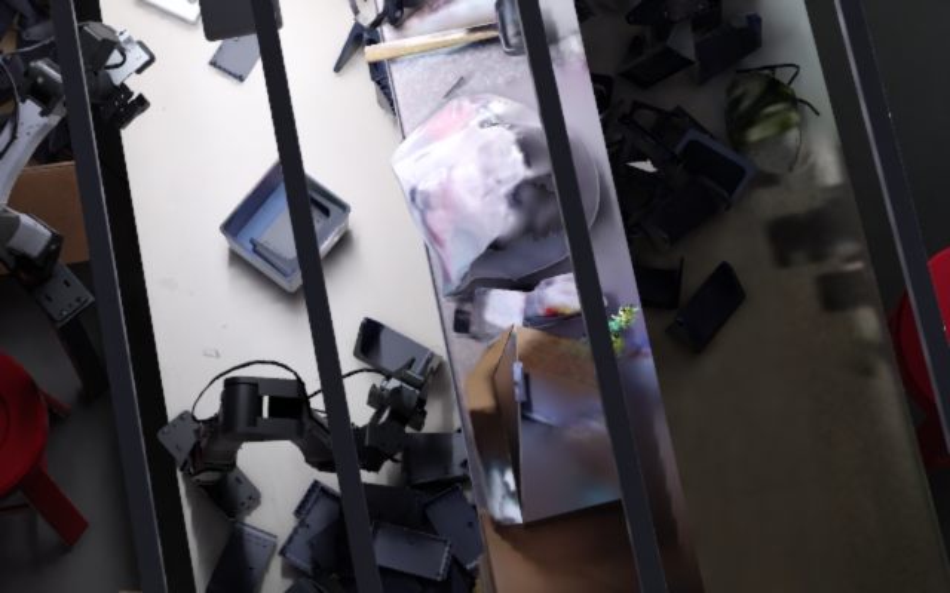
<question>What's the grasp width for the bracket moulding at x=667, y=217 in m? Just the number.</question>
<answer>0.07</answer>
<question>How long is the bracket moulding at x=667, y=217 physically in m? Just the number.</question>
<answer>0.14</answer>
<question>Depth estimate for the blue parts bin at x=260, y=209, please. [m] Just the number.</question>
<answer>4.60</answer>
